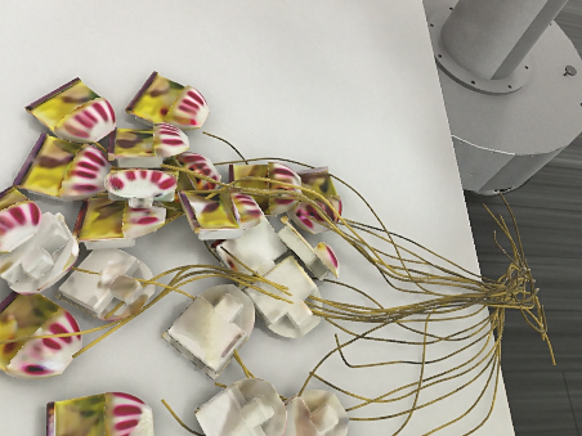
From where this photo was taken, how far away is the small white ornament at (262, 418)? About 213 millimetres
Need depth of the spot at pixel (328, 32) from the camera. About 376 millimetres
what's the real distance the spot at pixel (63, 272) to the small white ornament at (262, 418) About 112 millimetres
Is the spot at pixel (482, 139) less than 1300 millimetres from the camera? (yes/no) Yes
